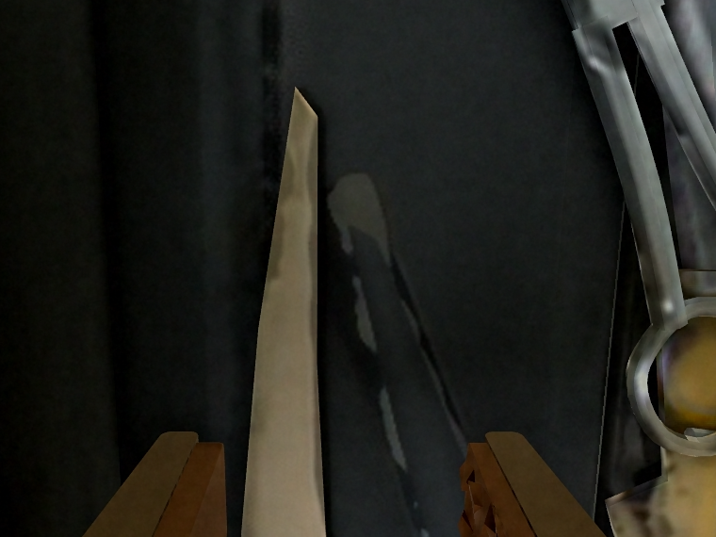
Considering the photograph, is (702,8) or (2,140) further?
(702,8)

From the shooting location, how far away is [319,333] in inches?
3.95

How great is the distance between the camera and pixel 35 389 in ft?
0.24

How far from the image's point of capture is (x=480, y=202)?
0.320ft

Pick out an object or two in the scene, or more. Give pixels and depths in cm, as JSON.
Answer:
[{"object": "beige tapered strip", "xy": [284, 491], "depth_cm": 10.3}]

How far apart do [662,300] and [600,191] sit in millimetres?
19

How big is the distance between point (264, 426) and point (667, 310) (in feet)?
0.21

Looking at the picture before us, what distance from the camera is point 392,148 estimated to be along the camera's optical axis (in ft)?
0.31

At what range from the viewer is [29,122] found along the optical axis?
71 mm

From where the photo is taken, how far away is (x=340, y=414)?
10.3 centimetres

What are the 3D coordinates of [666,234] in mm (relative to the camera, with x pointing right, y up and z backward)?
(46, 5, -95)

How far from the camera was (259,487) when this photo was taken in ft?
0.34

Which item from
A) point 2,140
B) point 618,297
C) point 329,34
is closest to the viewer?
point 2,140

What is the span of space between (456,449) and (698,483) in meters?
0.04

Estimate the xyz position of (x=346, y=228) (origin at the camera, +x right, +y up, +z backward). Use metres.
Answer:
(-0.002, 0.006, -0.097)

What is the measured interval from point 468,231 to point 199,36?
50 mm

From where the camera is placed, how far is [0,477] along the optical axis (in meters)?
0.07

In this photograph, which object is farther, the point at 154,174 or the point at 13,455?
the point at 154,174
